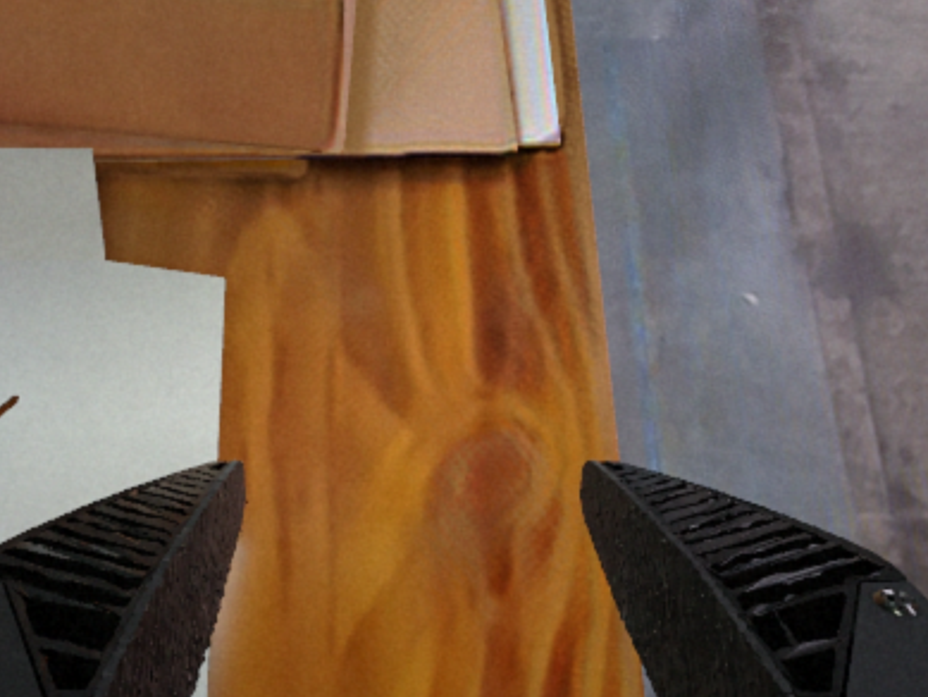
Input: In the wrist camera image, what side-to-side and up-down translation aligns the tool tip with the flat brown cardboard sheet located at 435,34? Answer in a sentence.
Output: Adjust 1.2 centimetres right and 8.4 centimetres up.
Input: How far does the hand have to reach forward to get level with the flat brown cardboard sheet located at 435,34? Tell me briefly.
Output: Approx. 13.3 centimetres.
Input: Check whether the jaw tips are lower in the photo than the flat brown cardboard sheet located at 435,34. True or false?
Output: True.
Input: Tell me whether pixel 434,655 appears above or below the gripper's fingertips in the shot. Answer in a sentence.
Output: Pixel 434,655 appears below the gripper's fingertips in the shot.
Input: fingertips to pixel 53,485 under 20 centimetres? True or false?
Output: True
